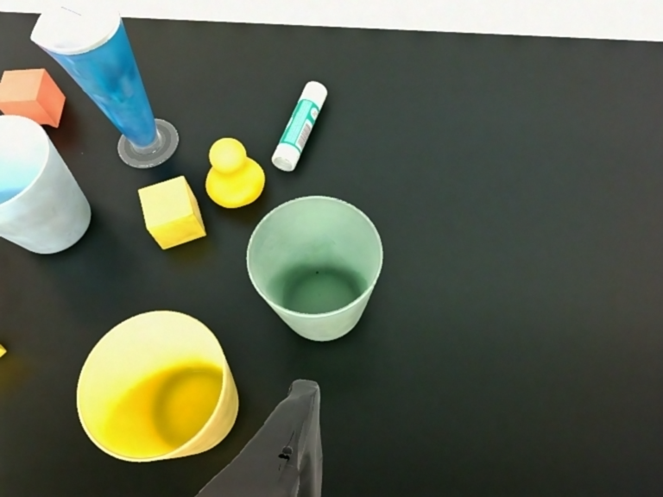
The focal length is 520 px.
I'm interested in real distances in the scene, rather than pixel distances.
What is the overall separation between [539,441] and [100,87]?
0.366 metres

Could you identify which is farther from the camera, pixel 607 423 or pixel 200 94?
pixel 200 94

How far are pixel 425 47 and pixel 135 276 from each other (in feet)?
1.049

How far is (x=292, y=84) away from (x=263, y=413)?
28.2 cm

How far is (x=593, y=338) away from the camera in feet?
1.137

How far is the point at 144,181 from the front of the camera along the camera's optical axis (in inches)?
16.58

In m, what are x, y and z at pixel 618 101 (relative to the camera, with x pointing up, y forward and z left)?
(0.123, 0.434, -0.240)

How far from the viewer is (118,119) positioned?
0.386 m

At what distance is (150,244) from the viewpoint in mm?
395

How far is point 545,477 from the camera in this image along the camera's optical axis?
31.1cm

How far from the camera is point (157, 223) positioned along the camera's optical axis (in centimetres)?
36.2

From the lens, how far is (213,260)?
1.267ft

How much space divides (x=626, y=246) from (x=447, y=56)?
0.222 m

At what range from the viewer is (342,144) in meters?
0.428

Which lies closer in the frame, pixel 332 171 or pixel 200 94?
pixel 332 171

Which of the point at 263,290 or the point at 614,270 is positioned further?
the point at 614,270

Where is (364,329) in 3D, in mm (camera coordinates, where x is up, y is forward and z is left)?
(-56, 357, -23)
